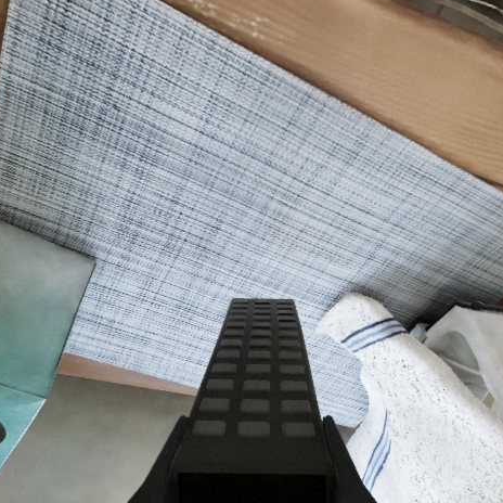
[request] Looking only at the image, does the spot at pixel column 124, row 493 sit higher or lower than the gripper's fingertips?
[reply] lower
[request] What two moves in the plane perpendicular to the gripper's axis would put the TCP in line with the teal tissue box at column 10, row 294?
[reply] 0.172 metres left and 0.021 metres down
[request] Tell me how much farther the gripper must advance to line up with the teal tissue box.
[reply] 0.156 metres
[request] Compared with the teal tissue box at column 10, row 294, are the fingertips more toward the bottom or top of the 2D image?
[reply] bottom
